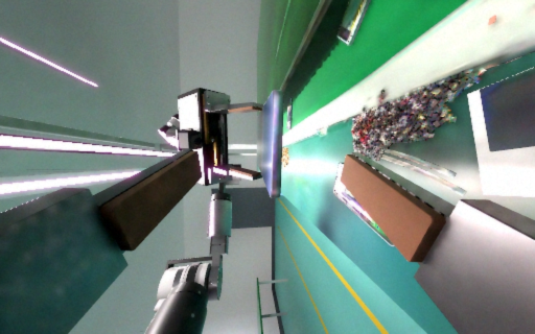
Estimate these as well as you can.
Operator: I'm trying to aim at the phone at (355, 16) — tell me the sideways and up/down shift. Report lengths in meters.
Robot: right by 0.172 metres, up by 0.194 metres
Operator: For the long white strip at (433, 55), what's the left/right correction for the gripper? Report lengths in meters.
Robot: right by 0.182 metres
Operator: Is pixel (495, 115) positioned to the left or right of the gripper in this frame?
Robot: right
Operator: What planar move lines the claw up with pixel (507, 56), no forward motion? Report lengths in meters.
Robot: right by 0.191 metres, up by 0.064 metres
